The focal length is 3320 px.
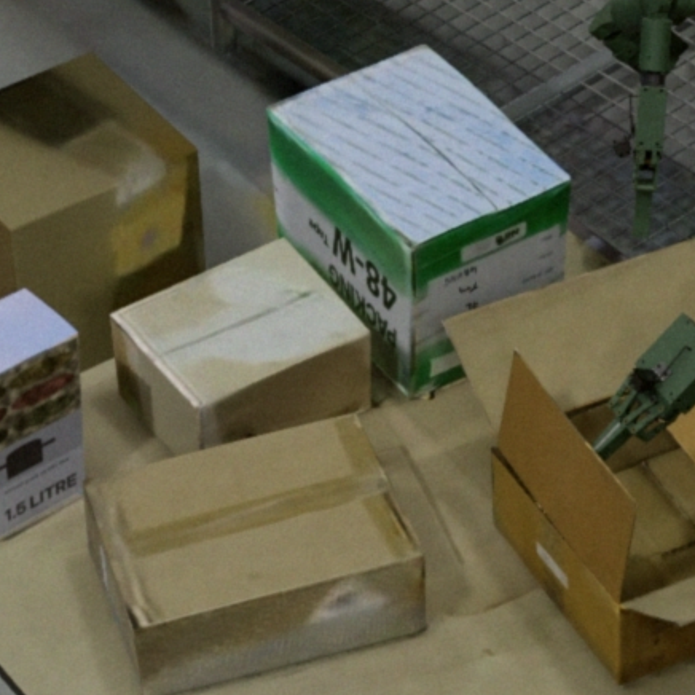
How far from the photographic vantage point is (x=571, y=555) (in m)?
4.45

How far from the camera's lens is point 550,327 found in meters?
4.67

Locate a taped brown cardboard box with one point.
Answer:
[251, 550]

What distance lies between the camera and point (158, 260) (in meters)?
5.95

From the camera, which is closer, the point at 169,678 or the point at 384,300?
the point at 169,678

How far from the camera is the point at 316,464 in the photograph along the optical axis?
15.099ft

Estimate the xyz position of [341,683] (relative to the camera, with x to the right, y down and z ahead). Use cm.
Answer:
(-0.8, 45.3, 448.3)

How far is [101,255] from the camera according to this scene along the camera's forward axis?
5.86 m

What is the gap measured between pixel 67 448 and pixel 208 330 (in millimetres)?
274

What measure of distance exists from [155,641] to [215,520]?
0.21 m

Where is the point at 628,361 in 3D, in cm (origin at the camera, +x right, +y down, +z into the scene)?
(39.6, 1.9, 467.8)

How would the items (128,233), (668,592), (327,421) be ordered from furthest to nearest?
(128,233) > (327,421) > (668,592)

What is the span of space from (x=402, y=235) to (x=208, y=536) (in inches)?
21.42

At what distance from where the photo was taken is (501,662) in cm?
450.7

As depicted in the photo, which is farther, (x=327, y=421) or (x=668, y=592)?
(x=327, y=421)

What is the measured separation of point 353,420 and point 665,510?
46.0 cm

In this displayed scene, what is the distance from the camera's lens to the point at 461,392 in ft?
16.14

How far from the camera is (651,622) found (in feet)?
14.44
